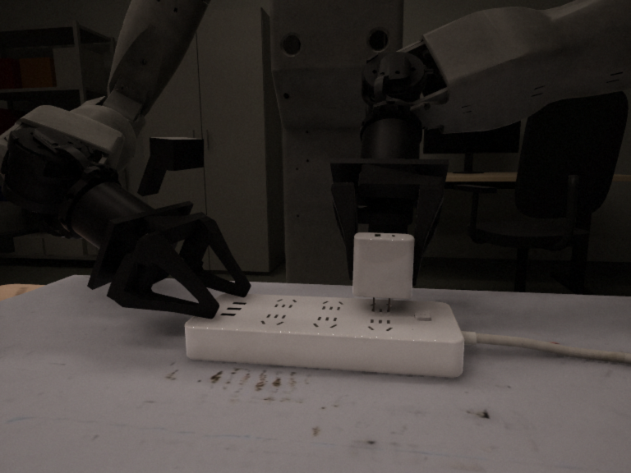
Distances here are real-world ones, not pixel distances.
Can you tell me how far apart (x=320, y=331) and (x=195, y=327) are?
3.81 inches

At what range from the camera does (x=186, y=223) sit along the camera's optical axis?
0.374 m

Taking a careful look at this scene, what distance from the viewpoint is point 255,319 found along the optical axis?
0.338 m

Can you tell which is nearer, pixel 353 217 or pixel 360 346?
pixel 360 346

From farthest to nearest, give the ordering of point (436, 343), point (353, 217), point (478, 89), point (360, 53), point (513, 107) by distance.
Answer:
point (360, 53)
point (513, 107)
point (478, 89)
point (353, 217)
point (436, 343)

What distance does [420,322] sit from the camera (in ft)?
1.075

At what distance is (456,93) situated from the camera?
1.343ft

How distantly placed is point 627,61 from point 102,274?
1.719 ft

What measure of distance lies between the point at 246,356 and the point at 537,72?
37.7 centimetres

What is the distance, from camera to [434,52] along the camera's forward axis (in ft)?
1.407

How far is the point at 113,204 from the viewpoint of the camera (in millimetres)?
361

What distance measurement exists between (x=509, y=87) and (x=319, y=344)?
314mm

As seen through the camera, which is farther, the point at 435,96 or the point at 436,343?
the point at 435,96

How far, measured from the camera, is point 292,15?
58.0 centimetres

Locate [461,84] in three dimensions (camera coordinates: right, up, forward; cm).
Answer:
(14.0, 14.5, 40.3)

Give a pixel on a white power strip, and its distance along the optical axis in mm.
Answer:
[338, 324], 324 mm

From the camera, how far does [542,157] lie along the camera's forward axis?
69.70 inches

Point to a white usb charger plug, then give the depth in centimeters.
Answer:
[384, 253], 33.0 centimeters

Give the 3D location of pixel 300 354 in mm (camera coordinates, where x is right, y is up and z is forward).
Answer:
(-11, -88, 313)
